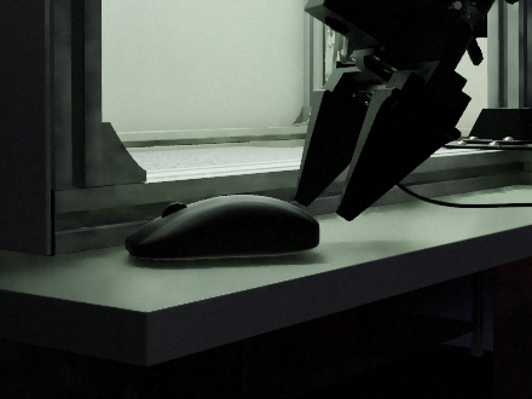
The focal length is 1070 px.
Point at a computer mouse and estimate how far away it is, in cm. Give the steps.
Location: (272, 237)
Opposite edges: (136, 230), (317, 222)
Size in the image = √((317 - 136)² + (230 - 222)²) = 181 px
Physical size ≈ 10.8 cm
Depth = focal length × physical size / size in the image = 1070 × 10.8 / 181 = 63.8 cm
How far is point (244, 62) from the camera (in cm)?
207.6
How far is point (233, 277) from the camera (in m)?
0.575
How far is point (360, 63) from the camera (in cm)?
68.1
